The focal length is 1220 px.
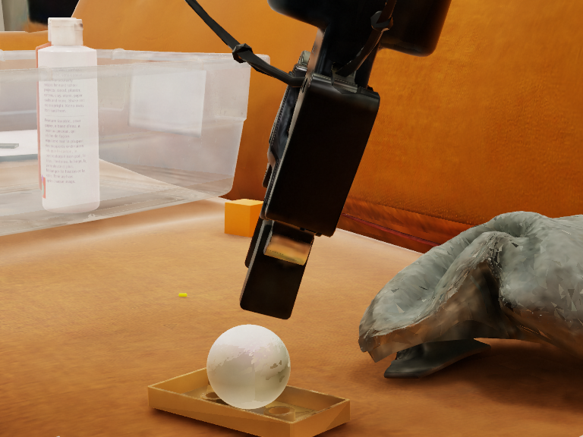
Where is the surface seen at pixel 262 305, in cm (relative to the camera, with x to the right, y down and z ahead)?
(-1.2, 3.6, 49.9)

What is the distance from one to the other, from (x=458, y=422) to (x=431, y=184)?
40.5 centimetres

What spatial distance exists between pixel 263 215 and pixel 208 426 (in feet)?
0.354

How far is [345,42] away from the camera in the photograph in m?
0.481

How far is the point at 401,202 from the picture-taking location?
3.116 feet

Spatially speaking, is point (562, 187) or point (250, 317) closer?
point (250, 317)

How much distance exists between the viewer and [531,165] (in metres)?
0.823

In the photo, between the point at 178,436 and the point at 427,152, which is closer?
the point at 178,436

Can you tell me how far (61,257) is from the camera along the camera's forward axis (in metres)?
0.885

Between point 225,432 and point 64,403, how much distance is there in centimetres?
8.9

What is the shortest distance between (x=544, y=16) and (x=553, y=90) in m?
0.060

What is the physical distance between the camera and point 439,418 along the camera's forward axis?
0.536 meters

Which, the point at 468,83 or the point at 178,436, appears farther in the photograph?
the point at 468,83

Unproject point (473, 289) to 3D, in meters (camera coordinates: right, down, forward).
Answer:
(0.088, 0.034, 0.588)

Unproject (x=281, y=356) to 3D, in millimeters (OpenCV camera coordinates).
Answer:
(-4, 61, 534)

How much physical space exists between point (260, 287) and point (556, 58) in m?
0.392

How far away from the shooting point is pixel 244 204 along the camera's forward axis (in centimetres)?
95.1

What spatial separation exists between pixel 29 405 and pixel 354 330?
0.199m

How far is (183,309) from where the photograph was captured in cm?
73.8

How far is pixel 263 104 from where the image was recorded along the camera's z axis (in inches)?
46.65

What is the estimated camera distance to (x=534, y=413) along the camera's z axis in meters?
0.540

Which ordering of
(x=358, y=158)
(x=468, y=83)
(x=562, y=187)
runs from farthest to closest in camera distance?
1. (x=468, y=83)
2. (x=562, y=187)
3. (x=358, y=158)

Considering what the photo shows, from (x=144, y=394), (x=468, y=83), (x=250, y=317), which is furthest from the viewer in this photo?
(x=468, y=83)
